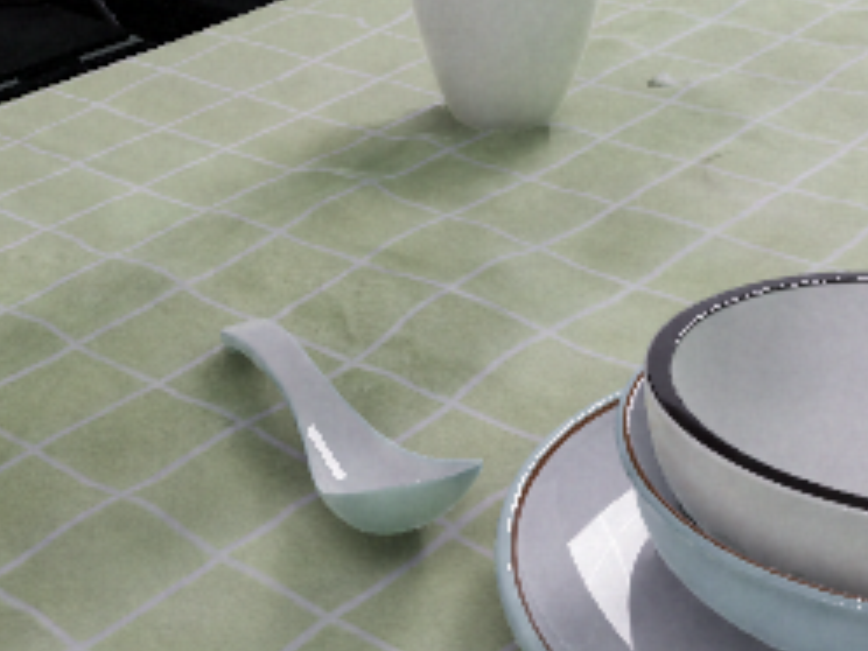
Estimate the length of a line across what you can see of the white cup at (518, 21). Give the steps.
Physical size ~ 6.9 cm
Opposite edges: (413, 21), (594, 21)
Size in pixels = 594 - 413 = 181 px
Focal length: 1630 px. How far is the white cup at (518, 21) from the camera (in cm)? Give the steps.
Distance from the camera = focal length * physical size / size in pixels = 1630 * 6.9 / 181 = 62.1 cm
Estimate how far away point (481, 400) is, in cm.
47.6
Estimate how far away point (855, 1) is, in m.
0.756
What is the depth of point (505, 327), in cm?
50.7
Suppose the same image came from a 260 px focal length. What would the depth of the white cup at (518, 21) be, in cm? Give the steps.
Distance from the camera = focal length * physical size / size in pixels = 260 * 6.9 / 181 = 9.9 cm
